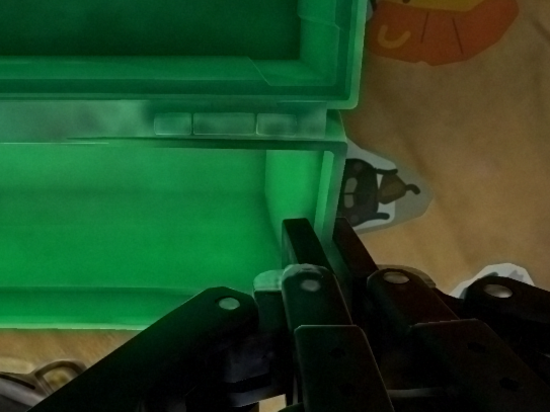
From this vantage point, how far off is the point at column 31, row 377? Use a full sentence.
=> From the viewpoint of this photo, the point at column 31, row 377 is 218 millimeters away.
How far is the point at column 24, row 92 from me, looking through this camera? Use a full sentence.
=> The depth of the point at column 24, row 92 is 127 millimeters.
What's the spatial distance between the point at column 45, row 233 and the point at column 513, row 192? Use a full sentence.
=> distance from the point at column 45, row 233 to the point at column 513, row 192 is roughly 159 millimeters
How far is the point at column 513, row 192 from where the picture was taken? Use a full sentence.
=> The point at column 513, row 192 lies at roughly 206 millimeters from the camera.
Depth to the point at column 177, row 269, please. Use a full sentence.
=> The point at column 177, row 269 lies at roughly 188 millimeters from the camera.
Give the depth of the point at column 45, row 233 relative to the camera. Use a full sentence.
=> The range from the camera to the point at column 45, row 233 is 190 millimeters.
Work out how far the point at column 78, row 176 is from the camera's viewpoint. Use a full sentence.
=> The point at column 78, row 176 appears at a camera distance of 185 millimeters.
So how far is the point at column 387, row 312 from the point at column 31, row 377? Use a full sentence.
=> The distance of the point at column 387, row 312 from the point at column 31, row 377 is about 162 millimeters.
